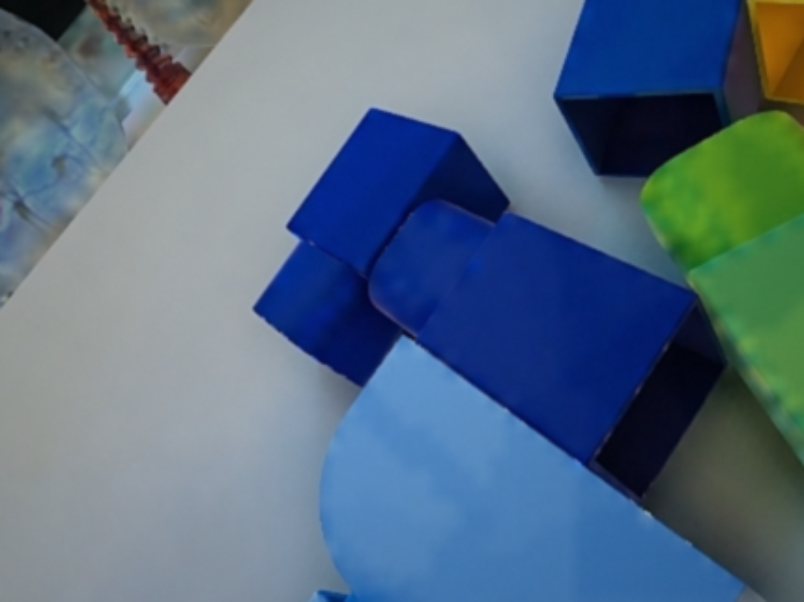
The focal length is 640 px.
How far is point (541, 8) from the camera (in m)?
0.193
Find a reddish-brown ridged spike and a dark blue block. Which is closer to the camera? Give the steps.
Reddish-brown ridged spike: pixel (156, 62), depth ≈ 98.7 cm
Dark blue block: pixel (657, 344), depth ≈ 9.6 cm
Depths: 9.6 < 98.7
Answer: dark blue block
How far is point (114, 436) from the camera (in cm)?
20.0
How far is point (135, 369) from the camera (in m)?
0.212
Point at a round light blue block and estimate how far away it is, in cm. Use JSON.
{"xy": [619, 601], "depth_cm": 8.2}
